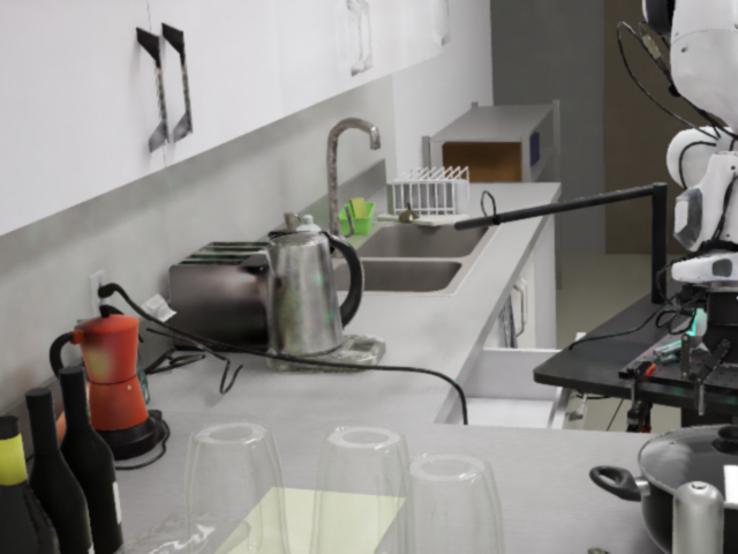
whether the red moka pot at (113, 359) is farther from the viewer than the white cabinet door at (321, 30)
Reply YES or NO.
NO
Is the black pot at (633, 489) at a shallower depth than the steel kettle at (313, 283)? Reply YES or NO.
YES
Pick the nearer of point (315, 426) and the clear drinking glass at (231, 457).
The clear drinking glass at (231, 457)
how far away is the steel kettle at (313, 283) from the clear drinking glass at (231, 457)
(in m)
0.89 meters
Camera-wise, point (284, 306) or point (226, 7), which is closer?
Point (226, 7)
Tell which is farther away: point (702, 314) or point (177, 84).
Point (702, 314)
